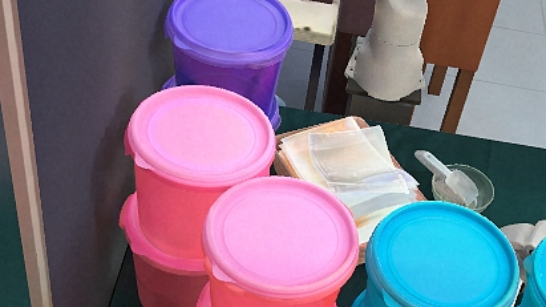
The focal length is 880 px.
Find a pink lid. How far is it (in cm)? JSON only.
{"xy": [226, 148], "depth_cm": 126.3}
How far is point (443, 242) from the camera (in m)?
1.217
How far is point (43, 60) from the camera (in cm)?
94.0
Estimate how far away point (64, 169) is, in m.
1.097
